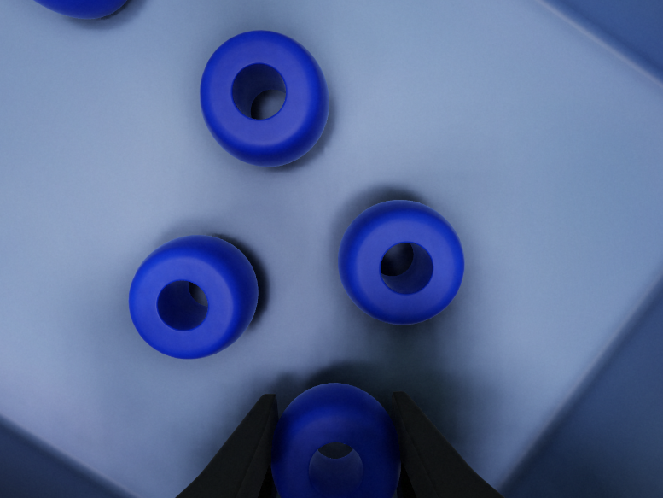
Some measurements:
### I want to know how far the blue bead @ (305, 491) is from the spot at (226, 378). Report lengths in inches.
about 1.6 in

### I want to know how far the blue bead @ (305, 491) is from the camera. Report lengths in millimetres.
about 86 mm

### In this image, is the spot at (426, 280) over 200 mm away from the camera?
nope

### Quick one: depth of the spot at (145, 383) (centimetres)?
about 11.7 cm

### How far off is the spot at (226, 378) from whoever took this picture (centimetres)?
about 11.7 cm

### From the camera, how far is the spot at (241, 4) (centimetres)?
about 10.6 cm

